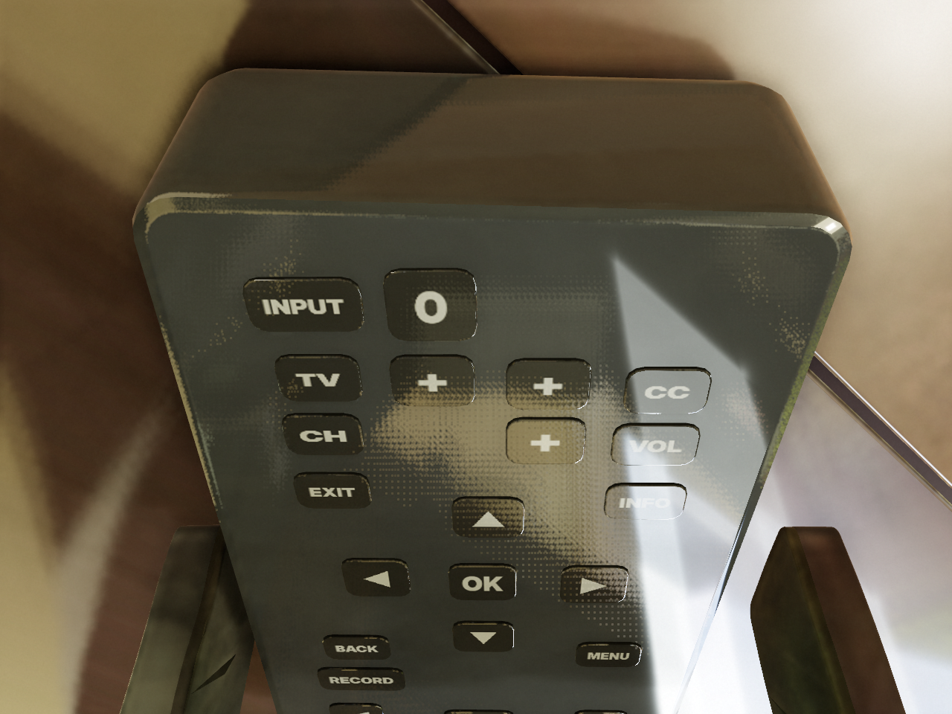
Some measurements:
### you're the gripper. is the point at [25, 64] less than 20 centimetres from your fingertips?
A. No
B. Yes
B

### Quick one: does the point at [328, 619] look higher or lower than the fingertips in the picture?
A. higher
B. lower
B

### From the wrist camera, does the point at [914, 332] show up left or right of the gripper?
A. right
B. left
A

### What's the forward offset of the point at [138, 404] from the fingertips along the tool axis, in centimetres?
0.8 centimetres

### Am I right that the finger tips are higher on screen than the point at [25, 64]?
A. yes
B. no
B

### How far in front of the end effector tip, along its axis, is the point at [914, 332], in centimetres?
0.8 centimetres

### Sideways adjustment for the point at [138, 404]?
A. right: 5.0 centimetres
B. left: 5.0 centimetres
B

